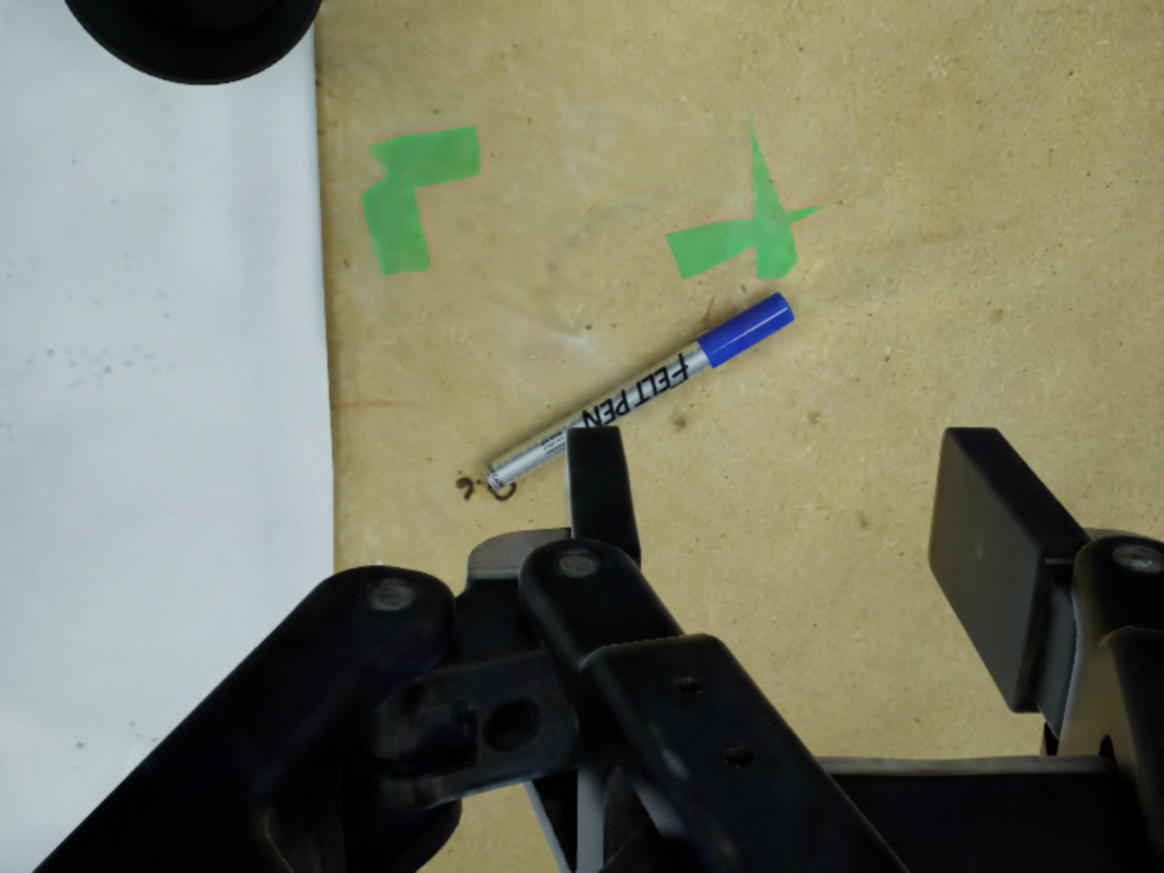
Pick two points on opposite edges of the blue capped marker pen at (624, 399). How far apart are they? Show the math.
True size ~ 11.8 cm
Edge pixels: (487, 480), (704, 353)
Size in the image = sqrt((704 - 487)**2 + (480 - 353)**2) = 251 px
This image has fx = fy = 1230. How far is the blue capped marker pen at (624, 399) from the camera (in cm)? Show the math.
Distance = focal length * true size / size in the image = 1230 * 11.8 / 251 = 57.8 cm
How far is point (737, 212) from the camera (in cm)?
56.6
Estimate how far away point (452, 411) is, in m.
0.577
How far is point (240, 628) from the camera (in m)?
0.597
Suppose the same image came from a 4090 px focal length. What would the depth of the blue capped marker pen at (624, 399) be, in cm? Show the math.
Distance = focal length * true size / size in the image = 4090 * 11.8 / 251 = 192.3 cm
